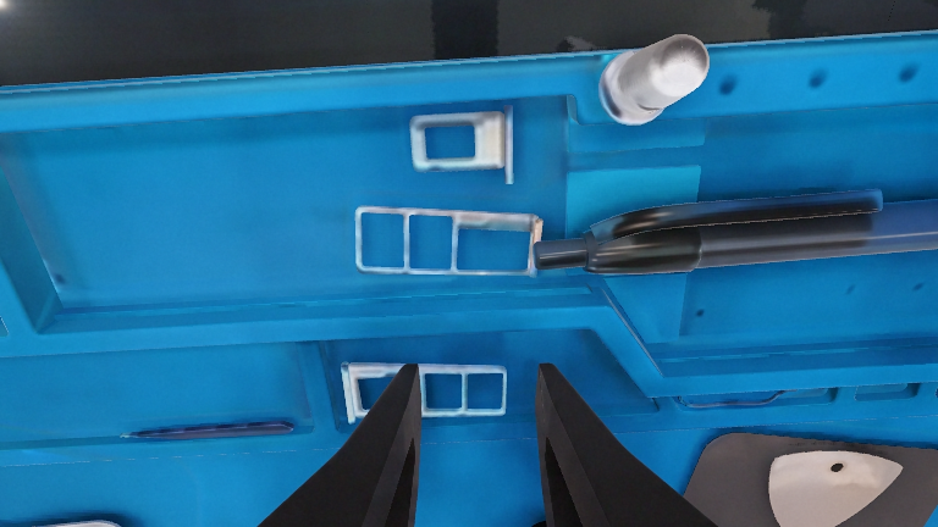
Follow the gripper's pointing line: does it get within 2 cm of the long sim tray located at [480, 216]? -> no
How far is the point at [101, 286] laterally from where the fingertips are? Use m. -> left: 0.08
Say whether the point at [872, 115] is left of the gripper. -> no
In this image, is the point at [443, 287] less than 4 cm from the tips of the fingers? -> yes
